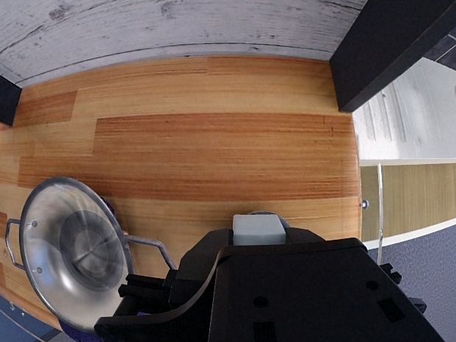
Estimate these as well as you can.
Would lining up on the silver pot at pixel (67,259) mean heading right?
No

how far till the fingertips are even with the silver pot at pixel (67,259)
Roughly 5 millimeters.

